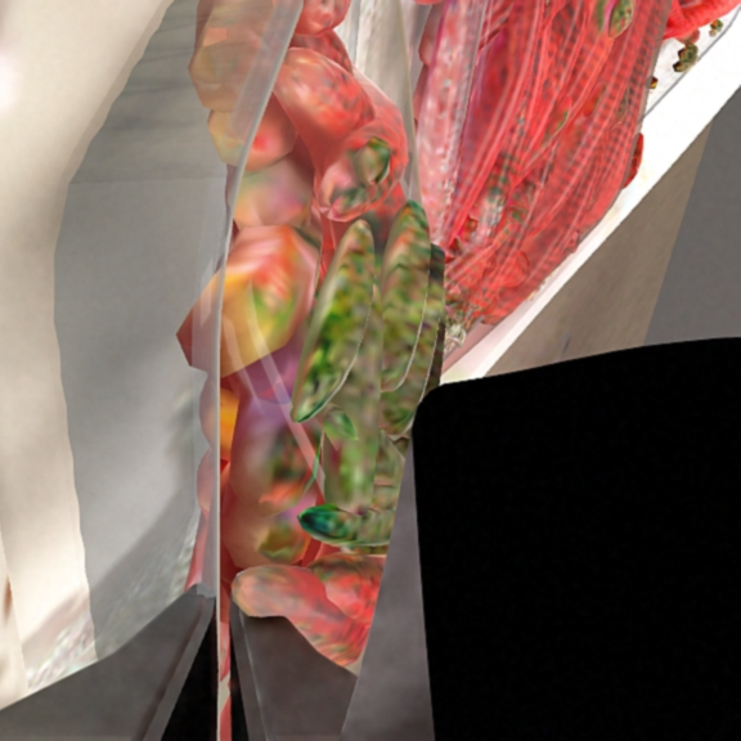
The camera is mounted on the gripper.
**State whether the chilies at (690, 39) appears left or right of the gripper. Tell me briefly.**
Looks like right.

**Given the gripper's current pointing direction, how far ahead of the fingertips is the chilies at (690, 39)? Tell me briefly.**
Something like 28.5 cm.

